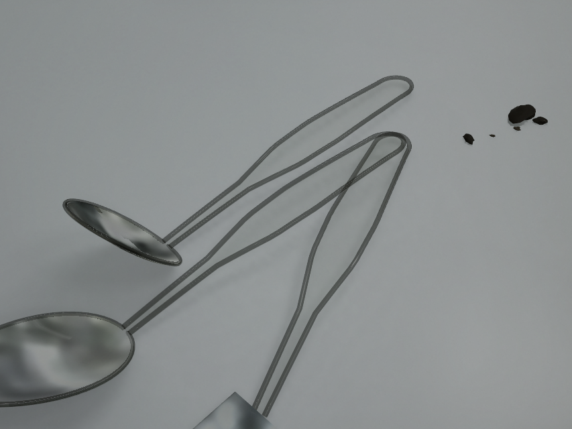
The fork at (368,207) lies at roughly 219mm from the camera.
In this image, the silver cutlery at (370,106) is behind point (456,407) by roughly 76mm.
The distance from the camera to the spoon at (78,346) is 192mm.
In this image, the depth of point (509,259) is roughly 209mm.
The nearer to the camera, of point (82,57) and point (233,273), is point (233,273).
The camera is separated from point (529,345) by 189mm.
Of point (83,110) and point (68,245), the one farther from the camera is point (83,110).
